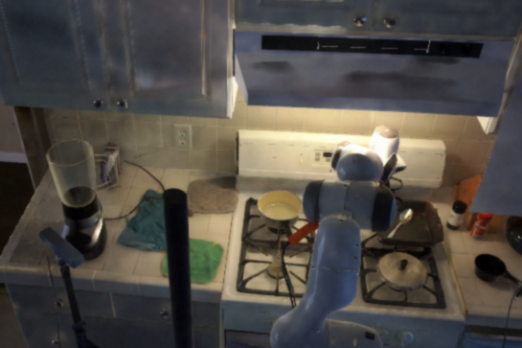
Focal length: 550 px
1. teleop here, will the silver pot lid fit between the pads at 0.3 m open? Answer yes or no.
Yes
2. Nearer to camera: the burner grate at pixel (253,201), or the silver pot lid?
The silver pot lid
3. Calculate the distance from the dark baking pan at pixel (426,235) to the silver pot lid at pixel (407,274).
0.24 m
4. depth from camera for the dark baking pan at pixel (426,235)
1.95 m
